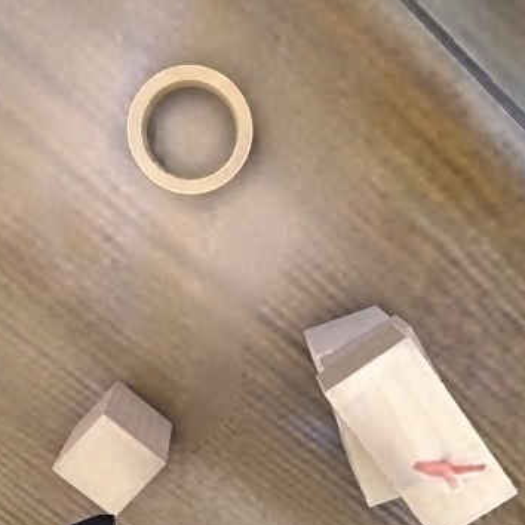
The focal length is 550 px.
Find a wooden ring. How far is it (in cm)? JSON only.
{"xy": [140, 152], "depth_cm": 18.4}
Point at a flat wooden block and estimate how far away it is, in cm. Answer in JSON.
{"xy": [401, 438], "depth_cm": 16.0}
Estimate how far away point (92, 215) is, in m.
0.204
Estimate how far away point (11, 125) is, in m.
0.196
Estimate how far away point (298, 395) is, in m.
0.220
